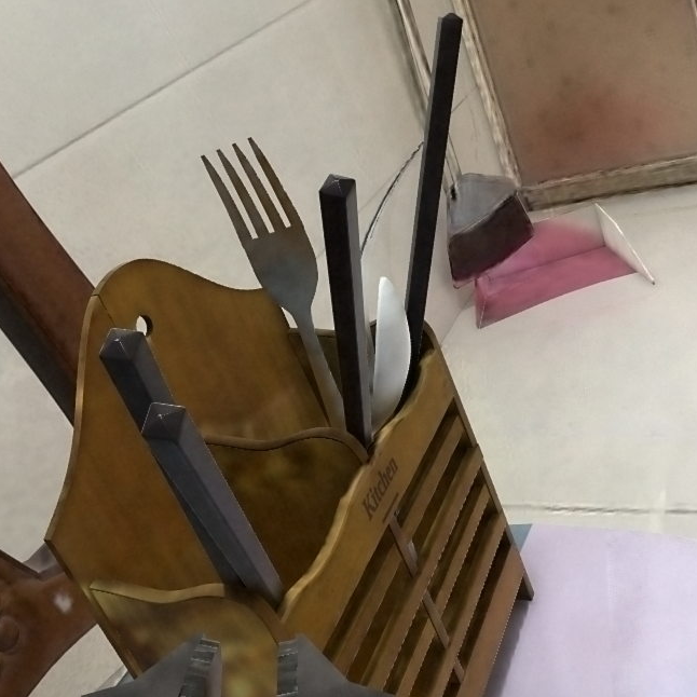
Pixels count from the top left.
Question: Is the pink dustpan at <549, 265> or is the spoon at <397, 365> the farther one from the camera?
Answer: the pink dustpan

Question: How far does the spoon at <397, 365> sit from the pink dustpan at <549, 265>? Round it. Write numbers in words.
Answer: fifty-six inches

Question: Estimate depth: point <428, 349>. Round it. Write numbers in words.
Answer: fourteen inches

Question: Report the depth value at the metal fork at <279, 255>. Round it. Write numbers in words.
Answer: fourteen inches

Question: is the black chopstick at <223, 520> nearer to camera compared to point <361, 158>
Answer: yes

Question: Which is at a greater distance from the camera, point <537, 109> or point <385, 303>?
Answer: point <537, 109>

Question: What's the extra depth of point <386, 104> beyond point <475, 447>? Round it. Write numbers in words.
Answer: forty-four inches

